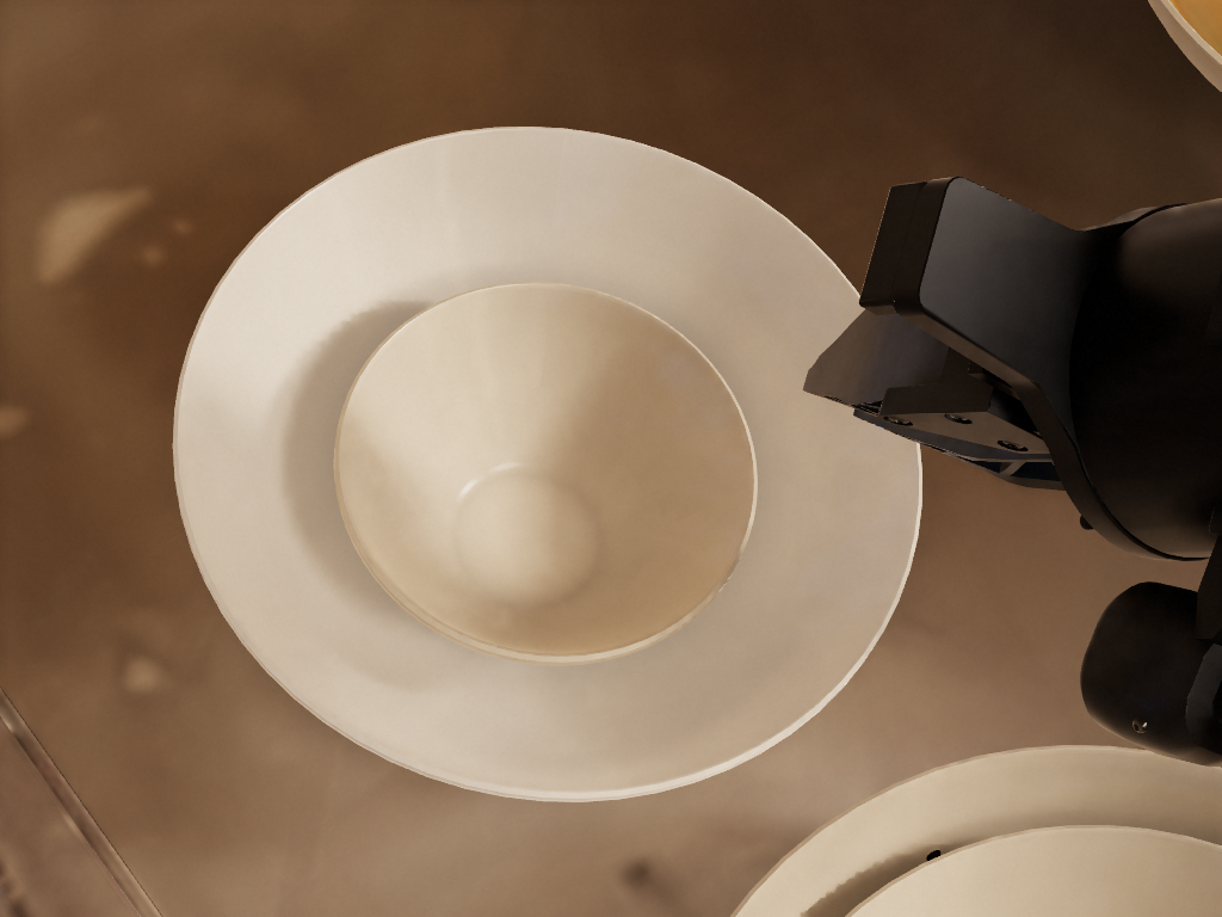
- Give the depth of the small white bowl at (537, 535) relative to the camera. I need it in centimeters.
- That's 68.6 cm.
- Planning a pinch grasp: is the small white bowl at (537, 535) narrower than the 24 cm finger gap? Yes or no?
- yes
